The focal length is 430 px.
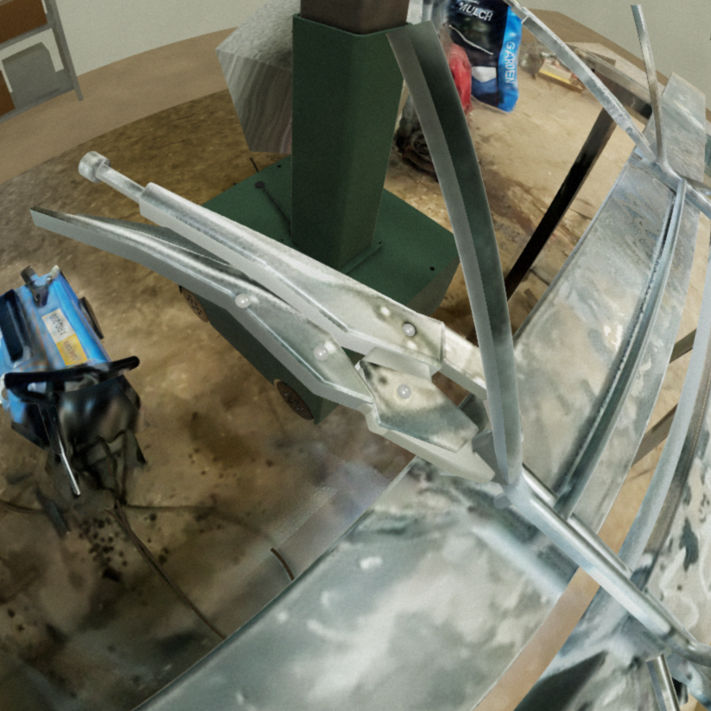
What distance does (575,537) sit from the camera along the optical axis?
0.16 meters

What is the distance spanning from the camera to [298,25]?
0.53m

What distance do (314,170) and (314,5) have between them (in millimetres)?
312

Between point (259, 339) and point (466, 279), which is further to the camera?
point (259, 339)

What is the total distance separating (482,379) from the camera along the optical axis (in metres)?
0.18

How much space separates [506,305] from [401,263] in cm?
91.6

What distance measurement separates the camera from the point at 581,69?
314 mm

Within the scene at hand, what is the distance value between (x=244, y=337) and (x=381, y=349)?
88.8cm

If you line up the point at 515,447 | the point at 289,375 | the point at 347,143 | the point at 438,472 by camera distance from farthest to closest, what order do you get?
the point at 289,375, the point at 347,143, the point at 438,472, the point at 515,447

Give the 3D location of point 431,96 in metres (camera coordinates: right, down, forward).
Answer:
(0.017, -0.053, 0.078)

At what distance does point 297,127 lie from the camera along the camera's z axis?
2.296ft

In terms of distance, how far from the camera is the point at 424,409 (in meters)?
0.16

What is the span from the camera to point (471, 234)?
0.10 m

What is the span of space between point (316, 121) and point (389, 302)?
24.32 inches

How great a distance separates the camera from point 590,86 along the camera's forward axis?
321 millimetres

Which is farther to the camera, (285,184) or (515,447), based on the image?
(285,184)

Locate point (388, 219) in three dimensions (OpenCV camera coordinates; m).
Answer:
(0.089, -0.348, 1.077)

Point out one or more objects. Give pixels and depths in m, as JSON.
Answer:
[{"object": "silver locking pliers", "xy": [401, 345], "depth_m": 0.167}]
